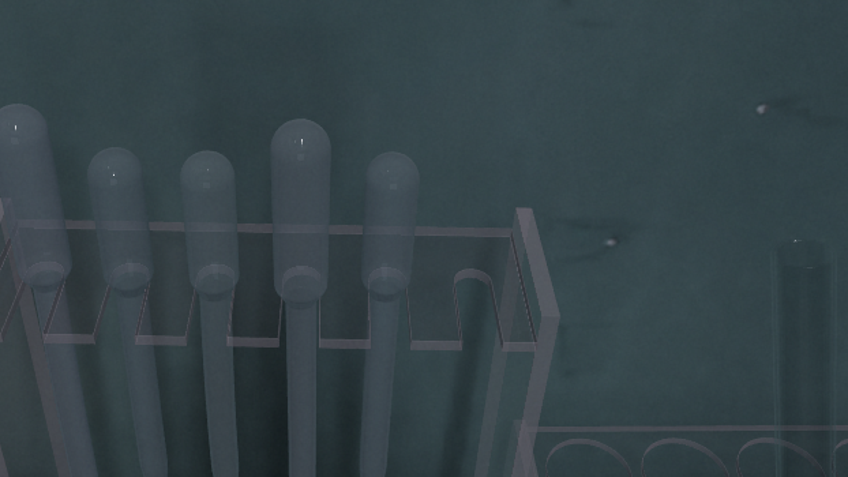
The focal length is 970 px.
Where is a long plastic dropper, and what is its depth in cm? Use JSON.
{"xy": [49, 250], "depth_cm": 25.1}
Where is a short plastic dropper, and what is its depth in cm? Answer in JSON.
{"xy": [210, 217], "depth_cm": 24.0}
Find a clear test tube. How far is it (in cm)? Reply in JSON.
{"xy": [798, 318], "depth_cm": 28.4}
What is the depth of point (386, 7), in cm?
27.1
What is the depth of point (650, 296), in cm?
34.3
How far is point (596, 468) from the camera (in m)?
0.401
